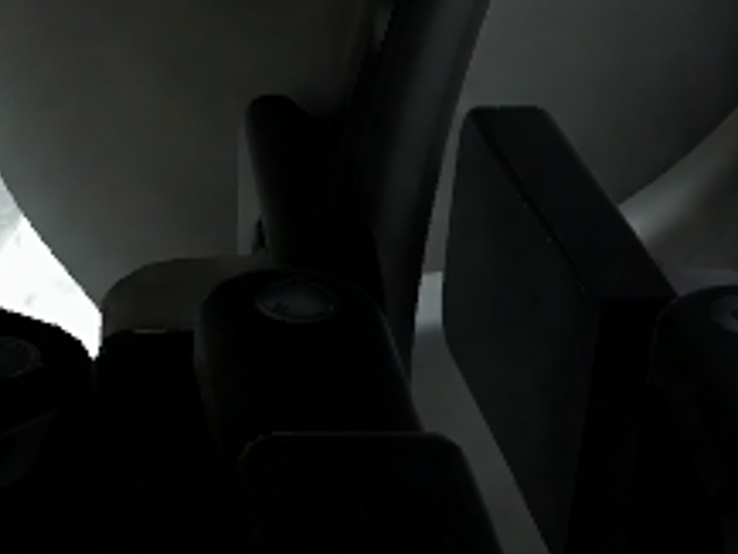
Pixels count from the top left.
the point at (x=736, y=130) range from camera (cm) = 34.7
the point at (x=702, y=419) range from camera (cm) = 12.3
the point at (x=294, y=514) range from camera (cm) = 9.9
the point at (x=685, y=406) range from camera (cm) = 12.6
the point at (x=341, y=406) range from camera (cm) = 11.6
